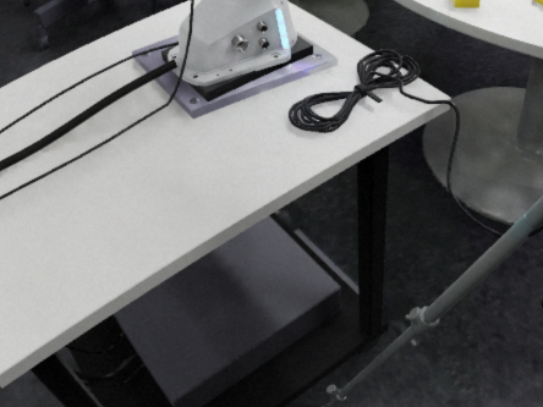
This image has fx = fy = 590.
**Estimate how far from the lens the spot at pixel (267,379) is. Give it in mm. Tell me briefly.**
Depth: 1251 millimetres.

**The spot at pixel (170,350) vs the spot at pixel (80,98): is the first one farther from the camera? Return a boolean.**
true

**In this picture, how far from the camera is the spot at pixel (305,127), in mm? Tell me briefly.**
Maybe 844 millimetres.

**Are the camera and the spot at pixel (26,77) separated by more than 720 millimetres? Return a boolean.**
true

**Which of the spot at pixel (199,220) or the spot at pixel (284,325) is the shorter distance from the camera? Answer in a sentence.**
The closer one is the spot at pixel (199,220).

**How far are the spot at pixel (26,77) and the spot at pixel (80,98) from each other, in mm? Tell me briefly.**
Approximately 175 millimetres.

